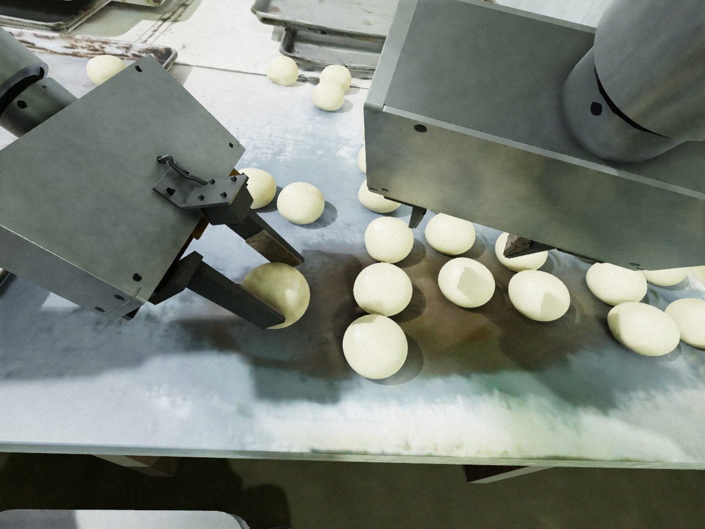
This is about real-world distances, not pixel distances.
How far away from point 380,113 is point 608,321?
39.6cm

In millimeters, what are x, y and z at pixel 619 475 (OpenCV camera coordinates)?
(844, 668, 1049)

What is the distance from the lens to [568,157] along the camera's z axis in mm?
98

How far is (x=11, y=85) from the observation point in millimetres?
168

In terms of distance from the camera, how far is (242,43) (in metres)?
0.73

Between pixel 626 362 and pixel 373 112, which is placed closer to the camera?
pixel 373 112

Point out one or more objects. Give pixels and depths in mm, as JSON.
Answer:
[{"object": "dough ball", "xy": [380, 292], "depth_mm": 322}]

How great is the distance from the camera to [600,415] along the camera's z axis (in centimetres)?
30.8

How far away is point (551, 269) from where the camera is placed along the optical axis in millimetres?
418

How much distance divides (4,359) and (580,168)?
0.41 metres

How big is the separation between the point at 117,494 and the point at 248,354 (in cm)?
91.8

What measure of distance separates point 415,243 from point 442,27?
321 millimetres

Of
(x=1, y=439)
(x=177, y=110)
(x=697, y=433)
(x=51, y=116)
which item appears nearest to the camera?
(x=51, y=116)

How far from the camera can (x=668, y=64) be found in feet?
0.21

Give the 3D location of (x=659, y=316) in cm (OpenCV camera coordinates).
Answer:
(31.3, 5.3, 33.9)

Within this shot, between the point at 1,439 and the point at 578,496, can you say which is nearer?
the point at 1,439

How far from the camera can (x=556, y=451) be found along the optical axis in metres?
0.28

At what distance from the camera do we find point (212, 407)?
0.27m
